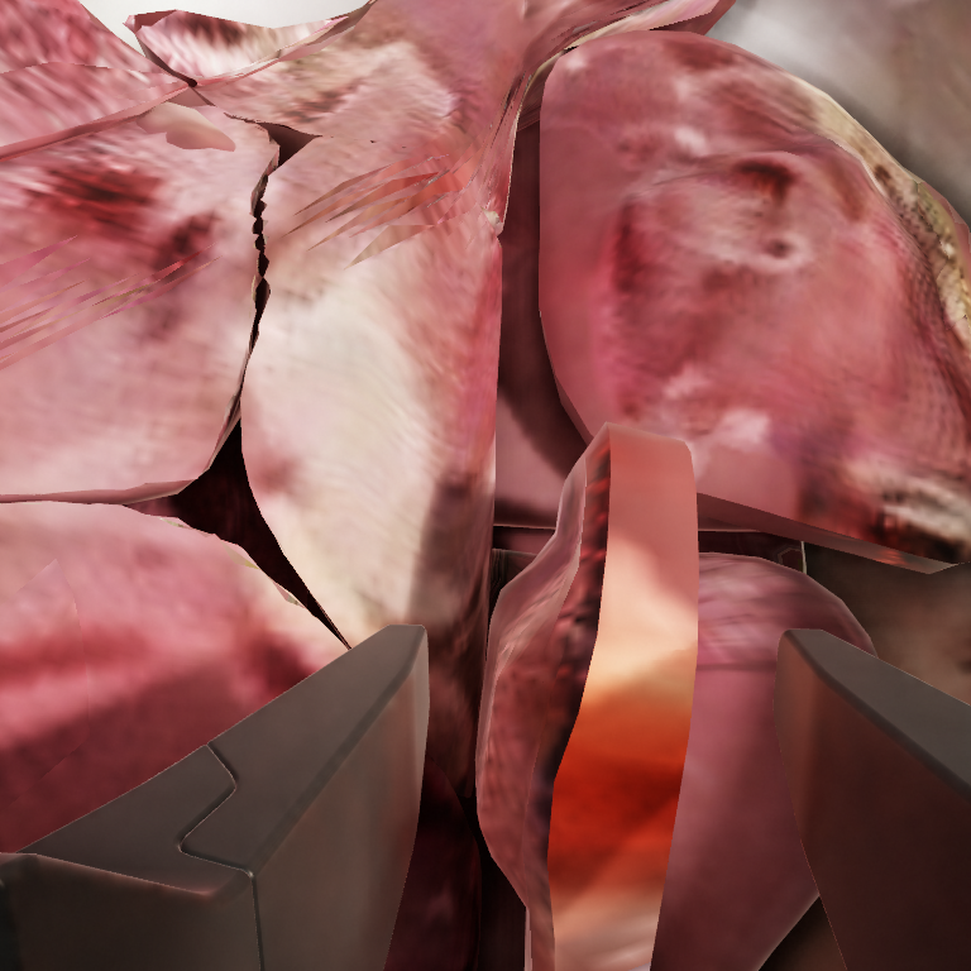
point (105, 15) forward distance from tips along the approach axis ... 16.5 centimeters
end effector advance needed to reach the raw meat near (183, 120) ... 6.4 centimeters
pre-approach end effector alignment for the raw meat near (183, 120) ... left 5.9 centimeters, then up 5.5 centimeters
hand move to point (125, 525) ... left 5.3 centimeters, then up 1.2 centimeters, then forward 1.0 centimeters
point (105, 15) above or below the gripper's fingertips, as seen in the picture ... above
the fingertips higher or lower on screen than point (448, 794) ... higher
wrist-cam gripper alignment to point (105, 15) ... left 10.8 centimeters, then up 7.8 centimeters
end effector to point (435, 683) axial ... 2.9 centimeters
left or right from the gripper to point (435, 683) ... left
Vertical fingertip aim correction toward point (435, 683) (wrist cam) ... down
